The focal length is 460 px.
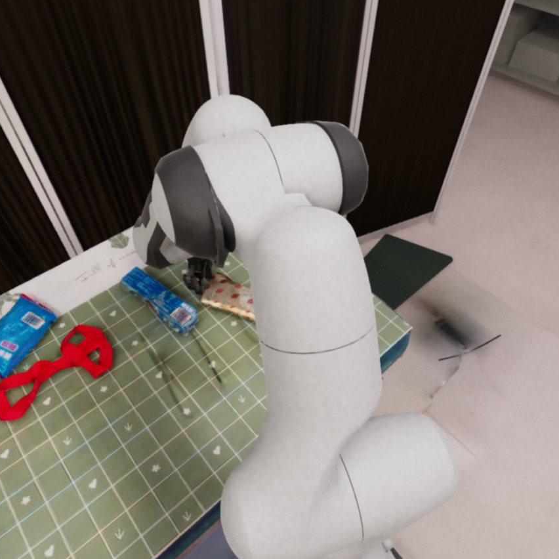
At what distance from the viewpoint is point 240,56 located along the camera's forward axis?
1.186 meters

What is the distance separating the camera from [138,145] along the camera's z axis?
1.301 m

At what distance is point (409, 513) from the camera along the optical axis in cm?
46.1

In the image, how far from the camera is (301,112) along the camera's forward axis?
4.730ft

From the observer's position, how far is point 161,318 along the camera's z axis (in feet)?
3.341

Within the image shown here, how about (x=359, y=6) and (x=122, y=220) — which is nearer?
(x=359, y=6)

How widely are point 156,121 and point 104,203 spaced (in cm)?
33.1

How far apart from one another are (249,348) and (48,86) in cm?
81.2

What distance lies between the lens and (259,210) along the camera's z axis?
40.0 cm

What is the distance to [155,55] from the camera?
112.3cm

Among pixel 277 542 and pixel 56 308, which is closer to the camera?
pixel 277 542

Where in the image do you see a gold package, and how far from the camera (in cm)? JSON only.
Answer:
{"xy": [222, 286], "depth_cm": 106.2}

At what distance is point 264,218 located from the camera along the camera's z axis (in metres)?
0.396

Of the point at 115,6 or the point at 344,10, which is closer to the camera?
the point at 115,6

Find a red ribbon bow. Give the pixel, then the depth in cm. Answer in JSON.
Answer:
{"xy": [73, 356], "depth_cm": 95.7}

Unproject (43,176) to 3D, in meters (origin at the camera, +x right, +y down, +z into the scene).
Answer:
(-0.667, -0.291, 1.277)

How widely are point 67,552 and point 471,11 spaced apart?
69.53 inches

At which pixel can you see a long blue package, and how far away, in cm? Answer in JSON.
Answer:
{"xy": [172, 316], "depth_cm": 99.5}

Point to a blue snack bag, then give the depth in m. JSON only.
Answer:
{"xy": [18, 335], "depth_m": 0.972}

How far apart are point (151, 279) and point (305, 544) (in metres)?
0.742

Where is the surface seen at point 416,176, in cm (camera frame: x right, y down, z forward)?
(58.7, -44.4, 195.4)
